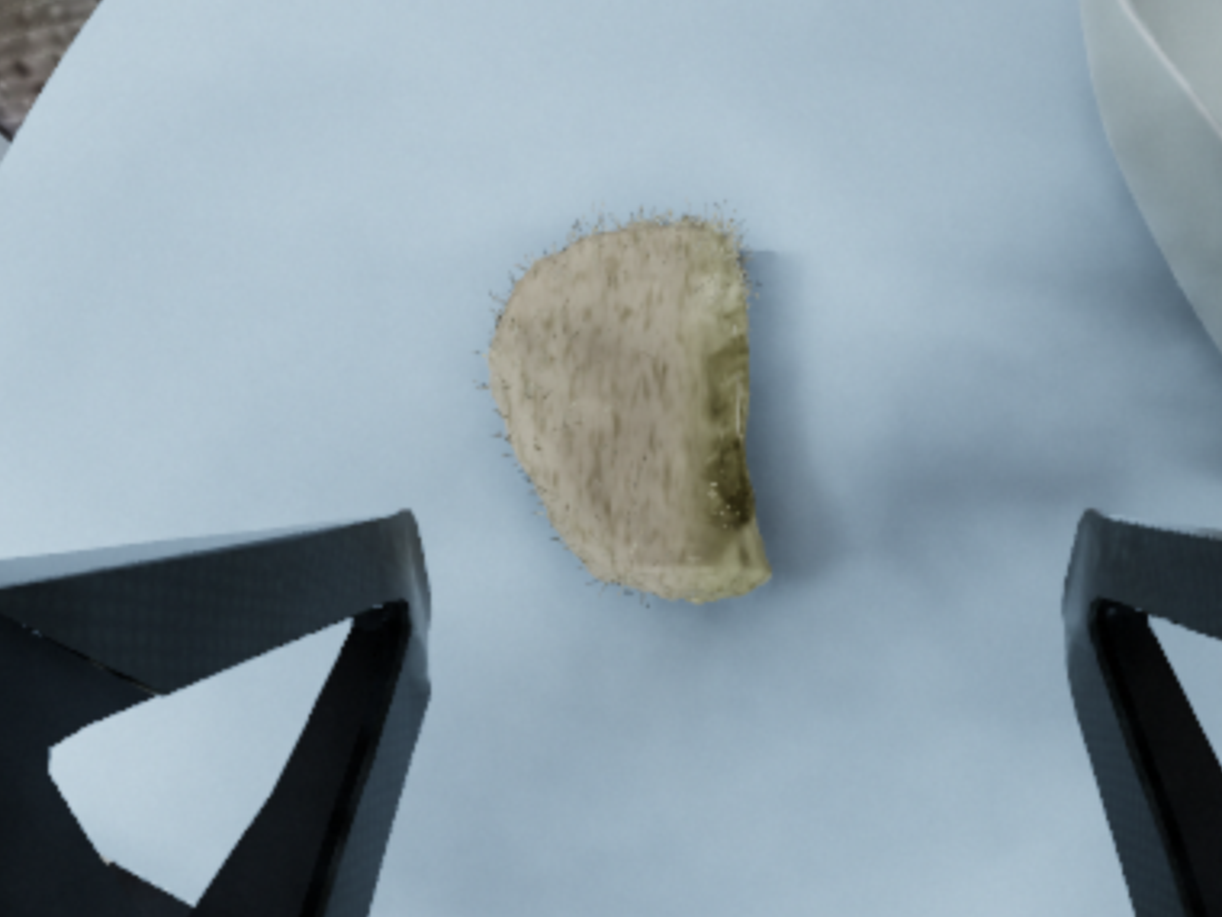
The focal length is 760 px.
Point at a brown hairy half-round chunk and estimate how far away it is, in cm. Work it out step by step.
Location: (586, 407)
Edges: (610, 228), (629, 594)
Apparent size = √((629 − 610)² + (594 − 228)²) = 366 px
Actual size ≈ 7.9 cm
Depth = focal length × actual size ÷ apparent size = 760 × 7.9 ÷ 366 = 16.4 cm
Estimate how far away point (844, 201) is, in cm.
20.4
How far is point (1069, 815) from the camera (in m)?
0.165
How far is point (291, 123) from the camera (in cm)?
21.6
